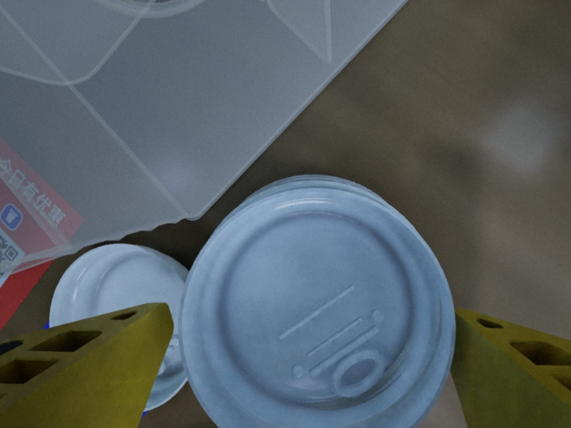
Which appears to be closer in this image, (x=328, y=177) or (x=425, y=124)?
(x=328, y=177)

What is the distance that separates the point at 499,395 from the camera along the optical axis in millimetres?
63

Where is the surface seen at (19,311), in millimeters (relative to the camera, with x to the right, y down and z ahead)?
(-160, 59, 181)

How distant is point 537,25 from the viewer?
0.375 ft

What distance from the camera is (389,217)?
0.086m

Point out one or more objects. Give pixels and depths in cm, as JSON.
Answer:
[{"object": "white lid", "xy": [260, 320], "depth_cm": 10.0}]

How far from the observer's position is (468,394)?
0.249ft

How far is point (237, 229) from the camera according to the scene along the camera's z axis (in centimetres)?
9.4

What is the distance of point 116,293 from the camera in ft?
0.533

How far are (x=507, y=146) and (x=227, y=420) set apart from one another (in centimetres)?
15.4

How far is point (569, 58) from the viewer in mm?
111

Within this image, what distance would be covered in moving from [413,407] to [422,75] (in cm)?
13.5

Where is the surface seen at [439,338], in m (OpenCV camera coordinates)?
(0.049, 0.039, 0.084)

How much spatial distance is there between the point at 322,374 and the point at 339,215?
57mm

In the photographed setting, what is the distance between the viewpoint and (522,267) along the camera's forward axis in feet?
0.381

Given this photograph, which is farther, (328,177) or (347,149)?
(347,149)

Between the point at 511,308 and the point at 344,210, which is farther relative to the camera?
the point at 511,308

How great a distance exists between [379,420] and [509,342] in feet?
0.157
